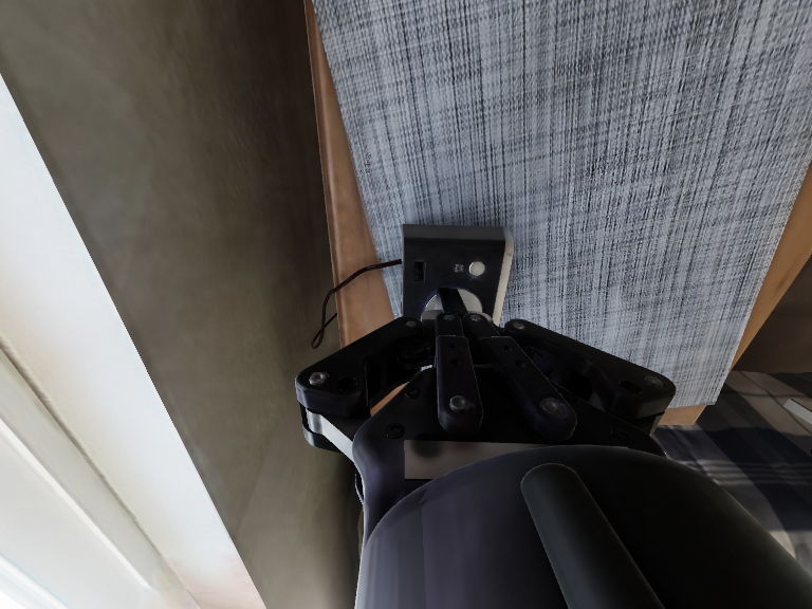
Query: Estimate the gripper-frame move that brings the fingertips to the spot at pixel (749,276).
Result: Right: 11.0 inches / down: 0.4 inches / forward: 2.8 inches.
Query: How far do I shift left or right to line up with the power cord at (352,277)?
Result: Left: 2.7 inches.
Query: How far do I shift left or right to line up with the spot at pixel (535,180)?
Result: Right: 3.0 inches.
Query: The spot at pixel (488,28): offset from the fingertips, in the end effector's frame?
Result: Right: 1.1 inches / up: 6.1 inches / forward: 3.0 inches.
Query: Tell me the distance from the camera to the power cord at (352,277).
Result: Around 9.2 inches.
